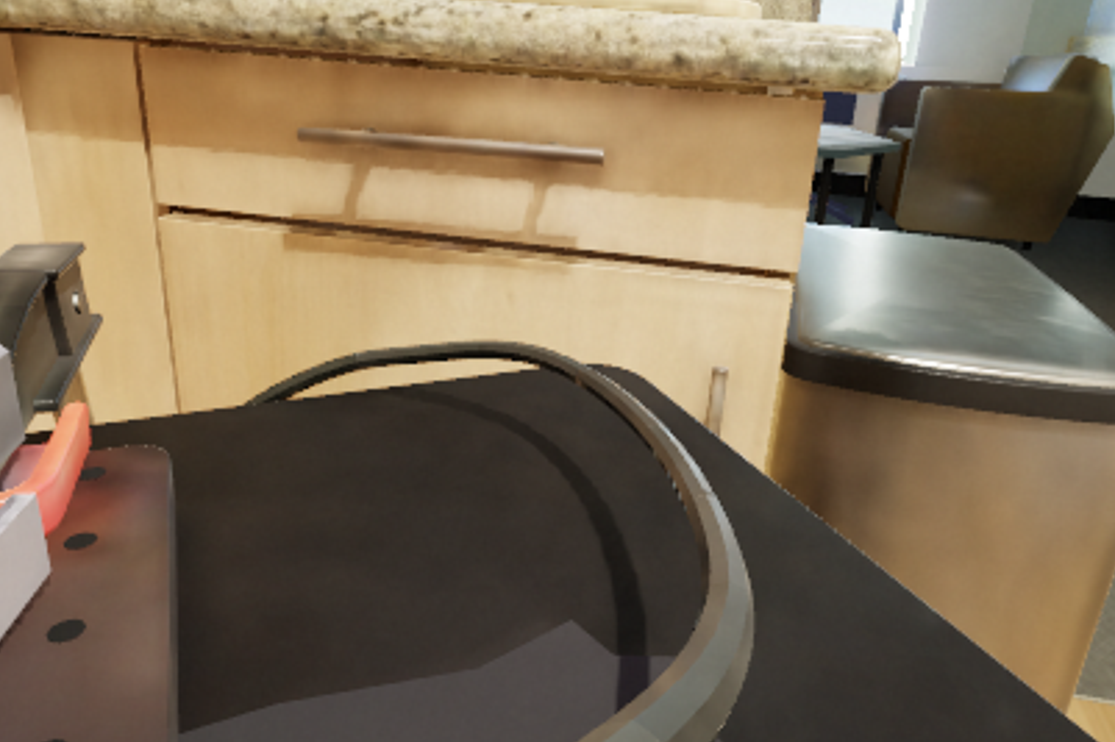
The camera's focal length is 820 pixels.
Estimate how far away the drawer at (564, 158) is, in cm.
56.7
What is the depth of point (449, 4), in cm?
49.6
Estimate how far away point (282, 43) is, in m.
0.52
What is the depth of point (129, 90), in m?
0.58
